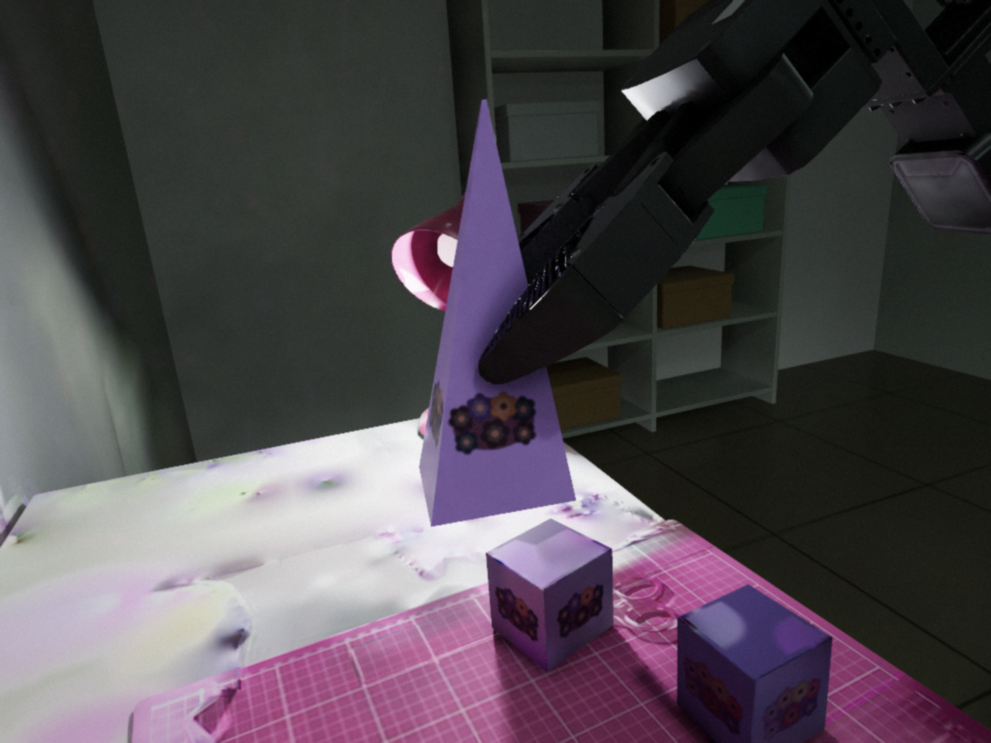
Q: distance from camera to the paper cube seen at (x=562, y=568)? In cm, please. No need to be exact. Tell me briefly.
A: Roughly 43 cm from the viewpoint.
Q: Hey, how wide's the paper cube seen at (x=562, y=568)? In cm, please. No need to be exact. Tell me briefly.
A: It's about 10 cm across.
